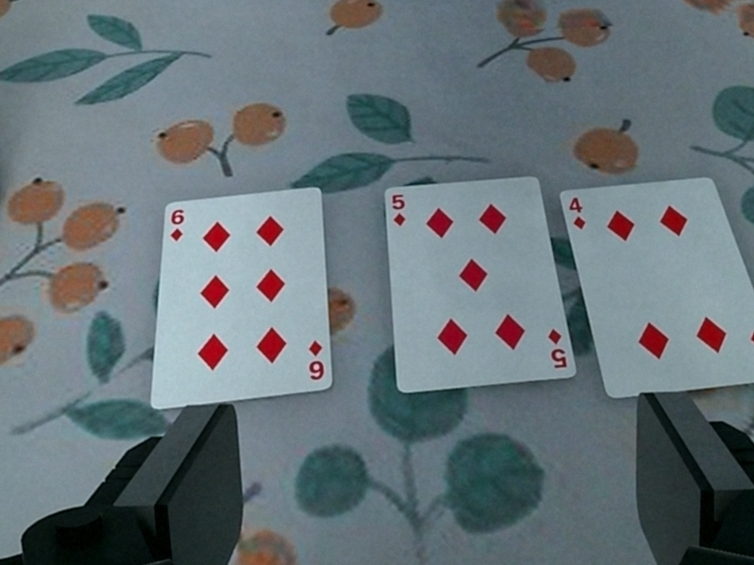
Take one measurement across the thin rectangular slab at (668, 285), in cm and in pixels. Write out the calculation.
Actual span ~ 5.7 cm
Edges: (586, 305), (745, 268)
Span in the image = sqrt((745 - 586)**2 + (305 - 268)**2) = 163 px
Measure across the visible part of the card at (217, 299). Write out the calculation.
Actual span ~ 5.7 cm
Edges: (158, 303), (327, 293)
Span in the image = sqrt((327 - 158)**2 + (303 - 293)**2) = 169 px
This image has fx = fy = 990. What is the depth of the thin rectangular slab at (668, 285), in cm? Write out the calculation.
Depth = focal length * actual span / span in the image = 990 * 5.7 / 163 = 34.6 cm
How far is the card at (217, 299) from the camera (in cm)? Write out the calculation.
Depth = focal length * actual span / span in the image = 990 * 5.7 / 169 = 33.4 cm
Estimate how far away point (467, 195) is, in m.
0.363
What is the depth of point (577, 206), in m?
0.358
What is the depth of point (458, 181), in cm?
37.2
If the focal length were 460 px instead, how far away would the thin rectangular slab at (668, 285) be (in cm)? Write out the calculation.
Depth = focal length * actual span / span in the image = 460 * 5.7 / 163 = 16.1 cm
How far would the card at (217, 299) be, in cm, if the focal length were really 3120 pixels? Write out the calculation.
Depth = focal length * actual span / span in the image = 3120 * 5.7 / 169 = 105.2 cm
